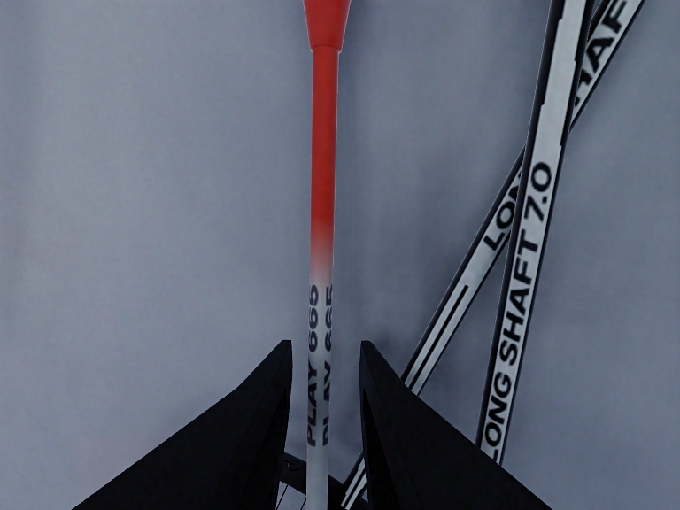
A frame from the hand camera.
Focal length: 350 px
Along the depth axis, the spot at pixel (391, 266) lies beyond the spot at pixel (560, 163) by 0.052 m.
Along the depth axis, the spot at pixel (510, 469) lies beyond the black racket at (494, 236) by 0.038 m.
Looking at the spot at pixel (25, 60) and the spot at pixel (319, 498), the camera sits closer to the spot at pixel (319, 498).
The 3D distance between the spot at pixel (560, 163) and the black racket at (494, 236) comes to 0.021 m.
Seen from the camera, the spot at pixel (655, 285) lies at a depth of 0.097 m.
